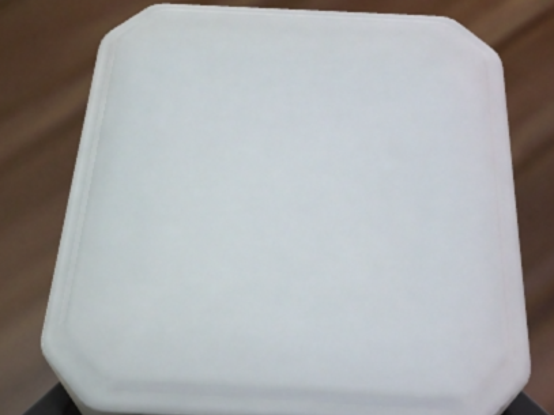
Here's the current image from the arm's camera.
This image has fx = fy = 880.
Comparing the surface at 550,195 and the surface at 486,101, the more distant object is the surface at 550,195.
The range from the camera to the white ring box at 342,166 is 95mm.
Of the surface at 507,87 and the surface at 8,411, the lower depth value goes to the surface at 8,411.
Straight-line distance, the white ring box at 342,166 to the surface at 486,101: 20mm.
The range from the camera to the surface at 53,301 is 90mm.
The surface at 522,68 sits 229mm from the camera.
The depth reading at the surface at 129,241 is 91mm.
